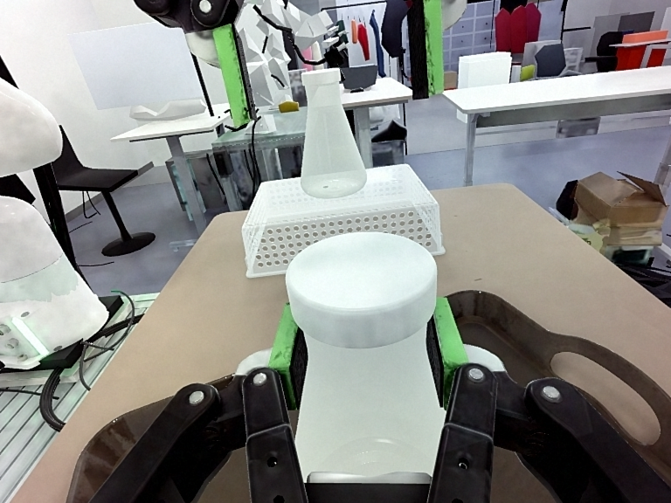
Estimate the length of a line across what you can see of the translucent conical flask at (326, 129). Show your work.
Real size ≈ 15.1 cm
Opposite edges: (321, 84), (336, 198)
Size in pixels = √((336 - 321)² + (198 - 84)²) = 115 px
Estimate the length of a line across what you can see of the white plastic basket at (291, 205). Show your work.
Real size ≈ 26.7 cm
Opposite edges: (242, 231), (439, 207)
Size in pixels = √((439 - 242)² + (231 - 207)²) = 198 px
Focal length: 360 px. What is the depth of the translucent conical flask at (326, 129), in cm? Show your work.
Depth = focal length · real size / size in pixels = 360 · 15.1 / 115 = 47.3 cm
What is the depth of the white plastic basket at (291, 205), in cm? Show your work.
Depth = focal length · real size / size in pixels = 360 · 26.7 / 198 = 48.5 cm
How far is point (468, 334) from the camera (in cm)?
36.2
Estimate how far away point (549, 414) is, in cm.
9.2
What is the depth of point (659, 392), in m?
0.25
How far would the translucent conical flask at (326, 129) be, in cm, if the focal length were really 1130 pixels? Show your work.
Depth = focal length · real size / size in pixels = 1130 · 15.1 / 115 = 148.4 cm
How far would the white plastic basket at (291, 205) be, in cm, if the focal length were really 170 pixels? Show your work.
Depth = focal length · real size / size in pixels = 170 · 26.7 / 198 = 22.9 cm
